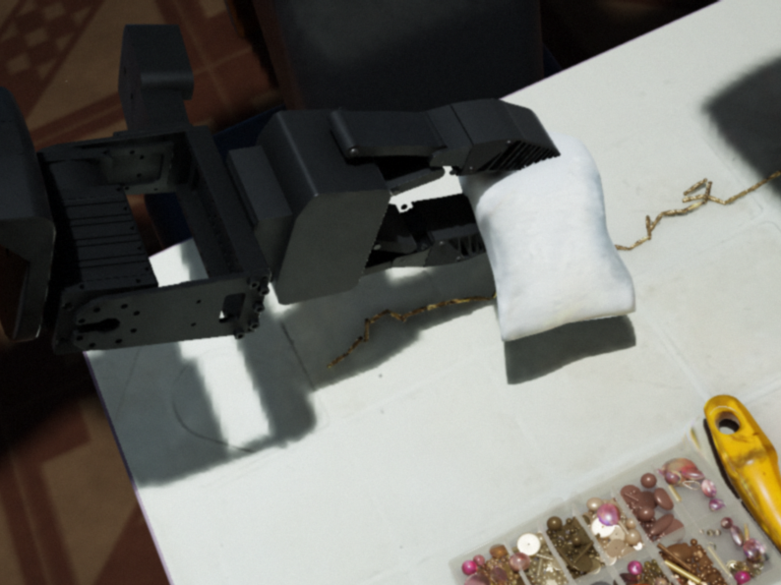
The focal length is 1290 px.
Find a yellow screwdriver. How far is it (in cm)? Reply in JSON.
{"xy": [752, 481], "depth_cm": 63.0}
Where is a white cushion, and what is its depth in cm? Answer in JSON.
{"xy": [565, 259], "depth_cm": 63.6}
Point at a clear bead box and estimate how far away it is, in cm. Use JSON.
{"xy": [773, 569], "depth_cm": 60.7}
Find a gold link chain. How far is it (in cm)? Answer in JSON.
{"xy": [649, 237], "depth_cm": 73.6}
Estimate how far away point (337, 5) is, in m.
0.80
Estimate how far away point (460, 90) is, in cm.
90.2
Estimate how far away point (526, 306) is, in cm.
64.1
